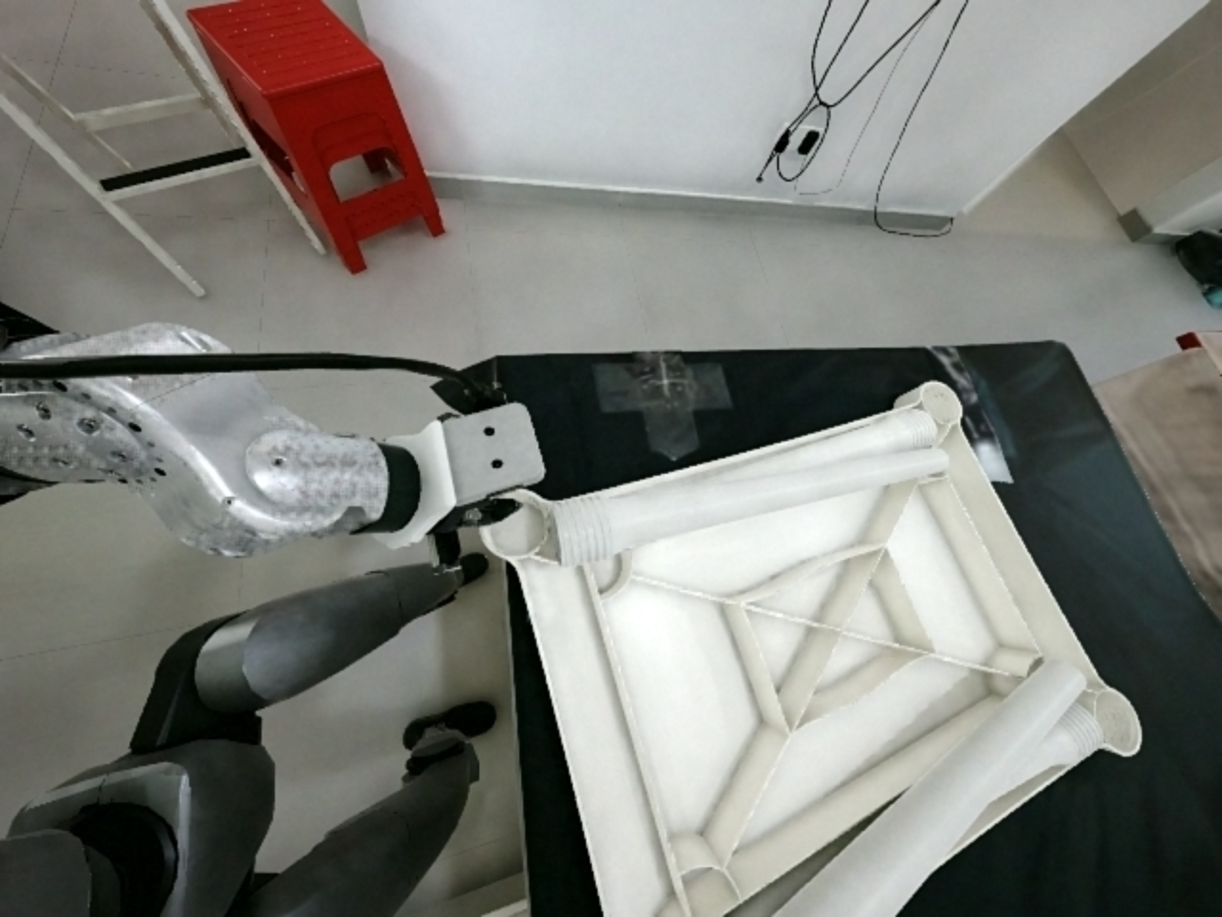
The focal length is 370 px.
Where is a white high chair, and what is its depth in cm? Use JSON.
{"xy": [170, 172], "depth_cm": 90.8}
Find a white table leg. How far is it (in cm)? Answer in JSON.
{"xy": [871, 866], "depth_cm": 27.2}
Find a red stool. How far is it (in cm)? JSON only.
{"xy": [312, 54], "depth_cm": 84.2}
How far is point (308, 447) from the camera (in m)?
0.165
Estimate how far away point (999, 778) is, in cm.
30.5
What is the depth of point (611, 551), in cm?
28.9
